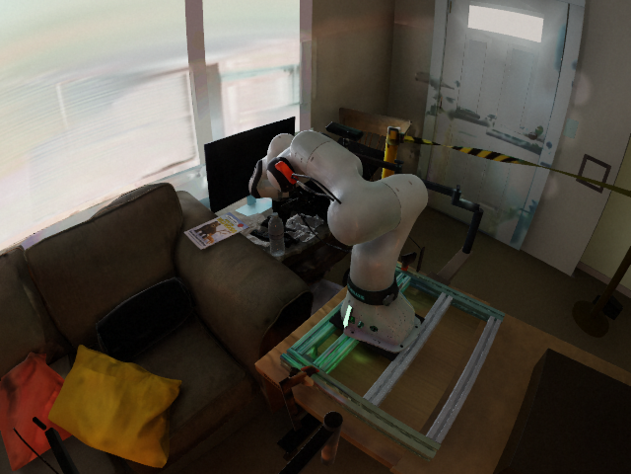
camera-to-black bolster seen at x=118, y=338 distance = 99.6 centimetres
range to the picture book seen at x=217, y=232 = 125.6 centimetres
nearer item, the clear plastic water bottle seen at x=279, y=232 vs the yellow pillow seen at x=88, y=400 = the yellow pillow
